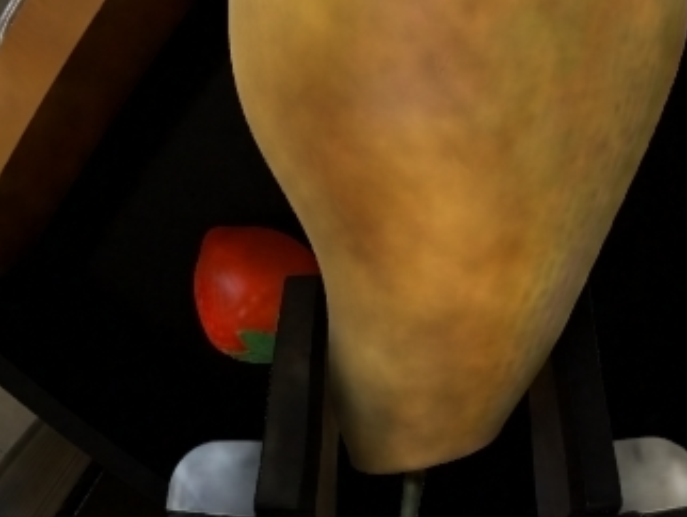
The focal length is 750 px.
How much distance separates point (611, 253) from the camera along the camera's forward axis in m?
0.254

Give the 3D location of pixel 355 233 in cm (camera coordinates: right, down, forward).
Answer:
(0.1, -0.3, 8.4)

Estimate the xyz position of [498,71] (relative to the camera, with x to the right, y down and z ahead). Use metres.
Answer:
(0.015, -0.018, 0.068)

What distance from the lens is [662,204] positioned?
0.245 m

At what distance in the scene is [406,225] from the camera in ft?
0.260

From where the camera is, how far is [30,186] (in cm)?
21.9

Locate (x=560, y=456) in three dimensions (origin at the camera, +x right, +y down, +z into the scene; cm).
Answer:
(2.6, 2.5, 8.8)

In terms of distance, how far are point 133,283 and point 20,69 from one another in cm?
12.0

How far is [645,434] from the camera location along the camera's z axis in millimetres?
280

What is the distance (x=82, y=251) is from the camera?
0.277 metres

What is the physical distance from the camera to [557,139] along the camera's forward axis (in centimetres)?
7.4

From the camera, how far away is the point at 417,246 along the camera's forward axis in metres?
0.080

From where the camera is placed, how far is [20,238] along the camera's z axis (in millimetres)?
249

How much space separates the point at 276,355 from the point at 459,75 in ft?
0.149

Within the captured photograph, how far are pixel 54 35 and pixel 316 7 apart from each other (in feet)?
0.408
